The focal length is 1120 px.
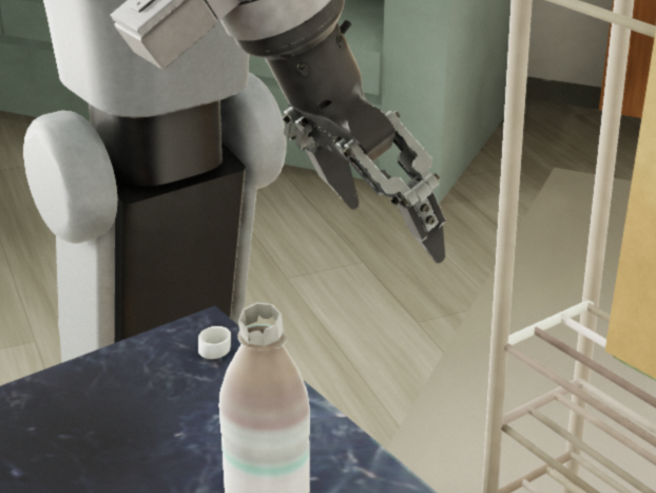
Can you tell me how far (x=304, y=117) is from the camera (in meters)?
0.724

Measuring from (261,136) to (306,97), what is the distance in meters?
0.588

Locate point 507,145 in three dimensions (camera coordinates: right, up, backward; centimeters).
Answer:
(22.9, 12.9, -141.9)

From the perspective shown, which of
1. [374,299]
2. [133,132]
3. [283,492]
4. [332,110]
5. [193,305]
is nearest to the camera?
[332,110]

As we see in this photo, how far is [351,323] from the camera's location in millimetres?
2489

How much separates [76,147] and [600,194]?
778 mm

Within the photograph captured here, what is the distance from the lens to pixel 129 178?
3.955 ft

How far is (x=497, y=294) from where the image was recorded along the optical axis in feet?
5.034

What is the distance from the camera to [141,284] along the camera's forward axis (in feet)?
4.173

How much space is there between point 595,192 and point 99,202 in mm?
752

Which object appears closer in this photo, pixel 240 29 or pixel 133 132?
pixel 240 29

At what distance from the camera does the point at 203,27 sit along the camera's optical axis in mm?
614

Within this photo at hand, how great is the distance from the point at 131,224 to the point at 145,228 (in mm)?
21

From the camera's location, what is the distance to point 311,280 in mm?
2651

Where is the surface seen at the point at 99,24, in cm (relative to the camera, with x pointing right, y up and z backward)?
(-22.0, 21.3, -107.4)

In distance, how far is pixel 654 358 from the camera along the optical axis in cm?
129.9

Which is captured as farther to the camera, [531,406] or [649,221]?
[531,406]

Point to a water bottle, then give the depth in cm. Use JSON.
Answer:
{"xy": [248, 400], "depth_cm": 77.9}
